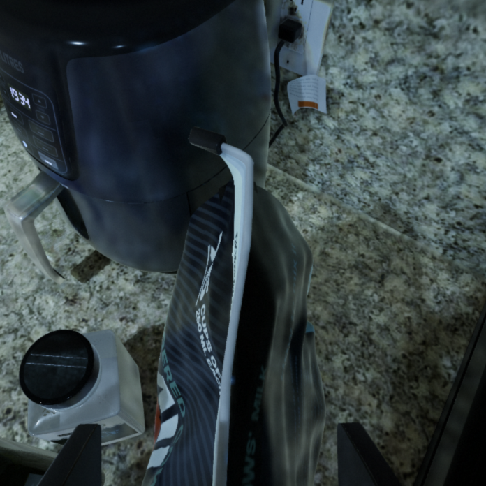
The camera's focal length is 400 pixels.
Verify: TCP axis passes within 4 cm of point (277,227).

no

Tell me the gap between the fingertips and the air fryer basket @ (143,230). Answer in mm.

It measures 307 mm.

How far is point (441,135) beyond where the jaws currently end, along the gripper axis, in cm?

30.1 cm.

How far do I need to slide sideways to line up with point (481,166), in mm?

Something like 274 mm right.

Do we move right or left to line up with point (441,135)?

For point (441,135), it's right.

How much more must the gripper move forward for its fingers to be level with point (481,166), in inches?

That'd be 11.7 in.

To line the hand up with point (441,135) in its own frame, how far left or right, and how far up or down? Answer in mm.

Shift 234 mm right and 156 mm up.

